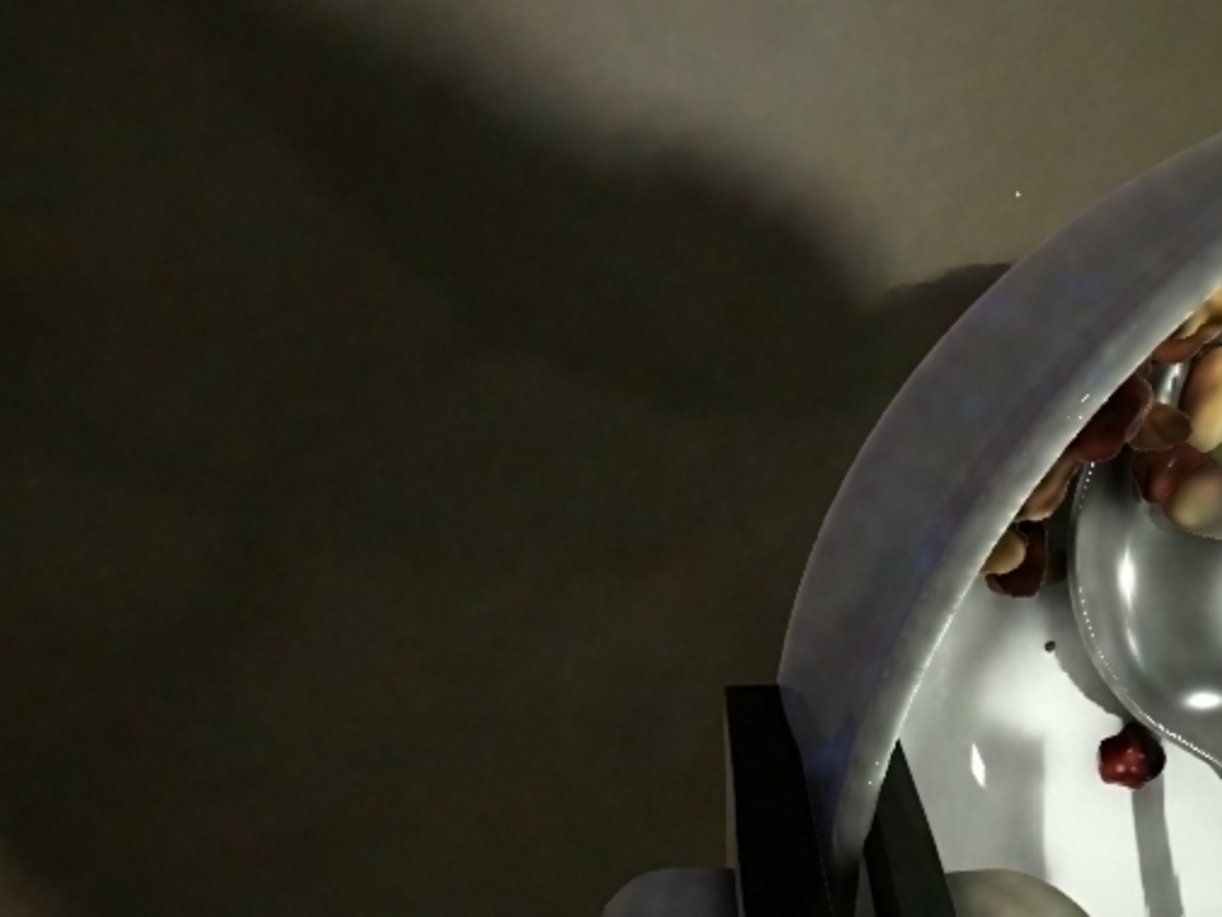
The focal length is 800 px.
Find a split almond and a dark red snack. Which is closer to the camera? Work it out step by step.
Split almond: pixel (1208, 506), depth ~ 11.6 cm
Dark red snack: pixel (1136, 765), depth ~ 13.9 cm
Depths: 11.6 < 13.9
Answer: split almond
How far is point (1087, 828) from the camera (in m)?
0.144
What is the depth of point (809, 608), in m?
0.086
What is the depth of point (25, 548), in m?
0.183
